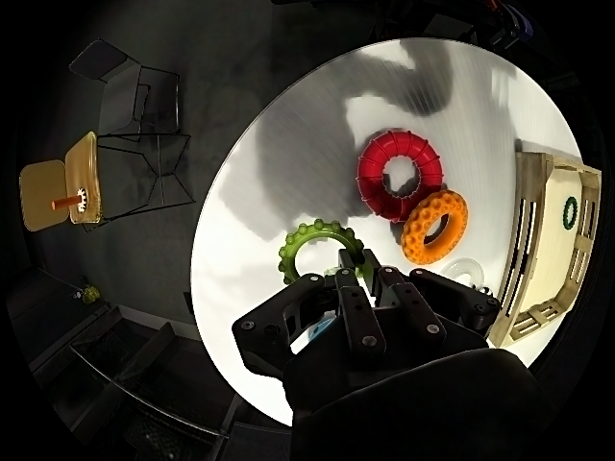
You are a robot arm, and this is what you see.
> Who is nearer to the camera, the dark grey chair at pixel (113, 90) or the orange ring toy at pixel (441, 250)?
the orange ring toy
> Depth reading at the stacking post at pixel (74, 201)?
55.8 centimeters
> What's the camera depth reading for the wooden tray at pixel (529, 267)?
16.8 centimeters
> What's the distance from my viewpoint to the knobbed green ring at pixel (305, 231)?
14.9 centimeters
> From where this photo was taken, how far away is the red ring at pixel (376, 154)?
18.2 centimeters
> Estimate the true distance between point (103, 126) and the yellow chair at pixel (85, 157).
53.4 centimeters
